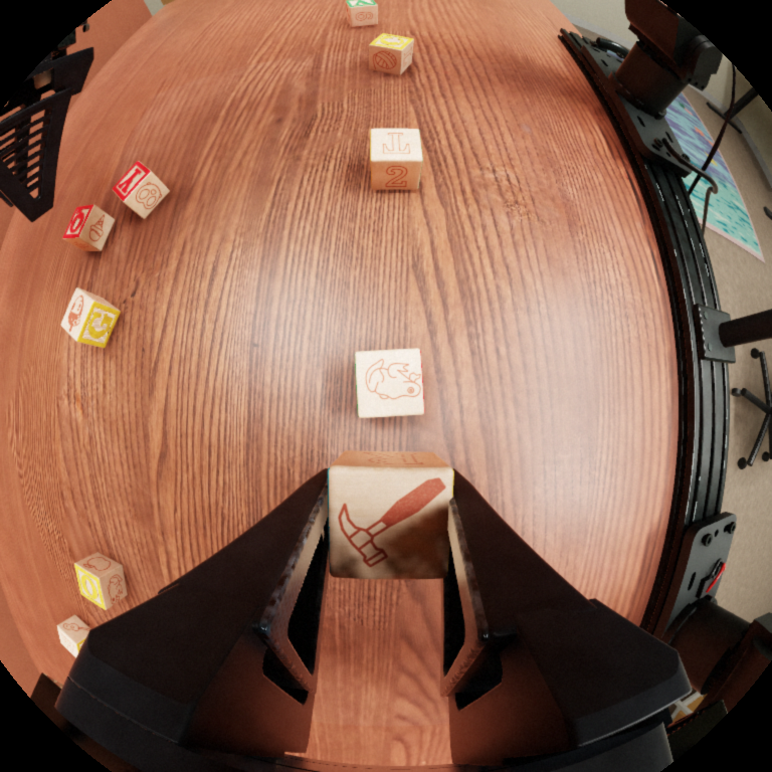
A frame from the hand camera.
Left or right of the gripper: the alphabet block at (364,16)?
[A] left
[B] right
A

Moving forward 50 centimeters along where it's aimed, does the hand stay short of the alphabet block at (364,16)?
[A] Yes
[B] No
B

